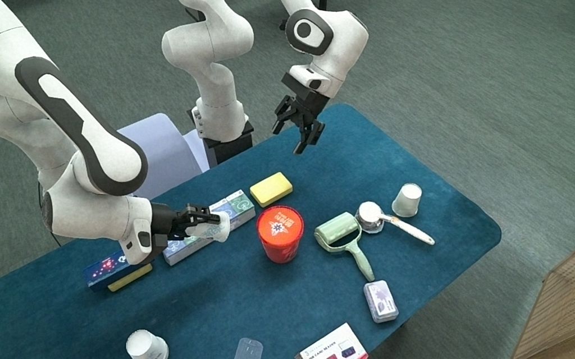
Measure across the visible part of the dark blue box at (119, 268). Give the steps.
Actual span ≈ 6.6 cm
Edges: (111, 254), (124, 277)
Span in the image = sqrt((124 - 111)^2 + (277 - 254)^2) = 26 px
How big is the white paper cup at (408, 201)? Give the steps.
Actual span ≈ 10.3 cm
Edges: (399, 215), (418, 186)
Span in the image = sqrt((418 - 399)^2 + (215 - 186)^2) = 35 px
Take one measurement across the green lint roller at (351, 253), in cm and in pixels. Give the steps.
Actual span ≈ 18.8 cm
Edges: (330, 220), (369, 281)
Span in the image = sqrt((369 - 330)^2 + (281 - 220)^2) = 72 px
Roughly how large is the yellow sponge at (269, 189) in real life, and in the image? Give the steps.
Actual span ≈ 11.5 cm
Edges: (254, 199), (287, 180)
Span in the image = sqrt((287 - 254)^2 + (199 - 180)^2) = 38 px
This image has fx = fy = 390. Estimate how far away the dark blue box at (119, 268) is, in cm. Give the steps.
Depth = focal length * actual span / span in the image = 390 * 6.6 / 26 = 99.0 cm
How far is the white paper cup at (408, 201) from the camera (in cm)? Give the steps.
Depth = focal length * actual span / span in the image = 390 * 10.3 / 35 = 114.8 cm
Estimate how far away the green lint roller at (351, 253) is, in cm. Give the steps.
Depth = focal length * actual span / span in the image = 390 * 18.8 / 72 = 101.8 cm
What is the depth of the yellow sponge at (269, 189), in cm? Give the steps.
Depth = focal length * actual span / span in the image = 390 * 11.5 / 38 = 118.0 cm
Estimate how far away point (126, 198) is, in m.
0.755
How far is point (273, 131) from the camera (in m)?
1.008
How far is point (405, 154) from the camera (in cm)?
128.0
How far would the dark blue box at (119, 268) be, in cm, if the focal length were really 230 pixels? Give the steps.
Depth = focal length * actual span / span in the image = 230 * 6.6 / 26 = 58.4 cm
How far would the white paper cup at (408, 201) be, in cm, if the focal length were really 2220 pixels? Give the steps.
Depth = focal length * actual span / span in the image = 2220 * 10.3 / 35 = 653.3 cm
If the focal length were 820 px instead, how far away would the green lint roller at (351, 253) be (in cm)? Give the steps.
Depth = focal length * actual span / span in the image = 820 * 18.8 / 72 = 214.1 cm
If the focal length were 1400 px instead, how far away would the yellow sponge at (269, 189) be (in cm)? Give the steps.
Depth = focal length * actual span / span in the image = 1400 * 11.5 / 38 = 423.7 cm
